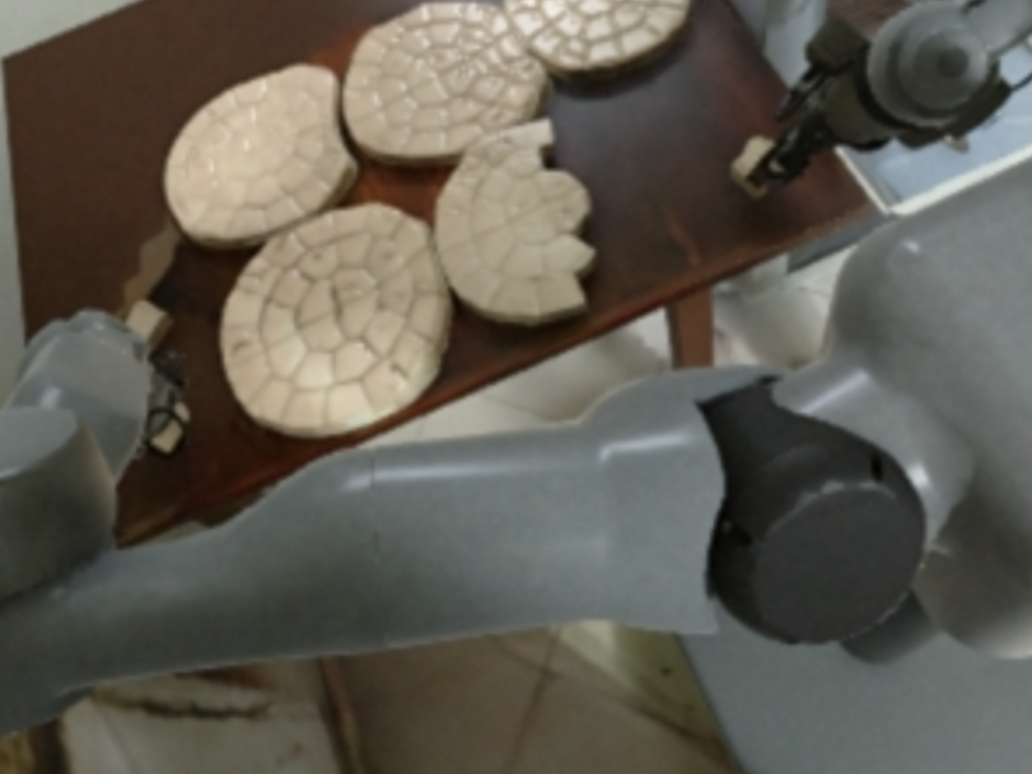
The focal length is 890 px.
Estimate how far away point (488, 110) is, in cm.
112.2
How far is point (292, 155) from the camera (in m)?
1.150
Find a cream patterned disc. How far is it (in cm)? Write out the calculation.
Position in the image: (337, 281)
Edge pixels: (224, 359), (447, 285)
Size in pixels = √((447 − 224)² + (359 − 285)²) = 235 px
Real size ≈ 27.0 cm
Distance from the camera = focal length × real size / size in pixels = 890 × 27.0 / 235 = 102.3 cm
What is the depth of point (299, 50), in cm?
126.5
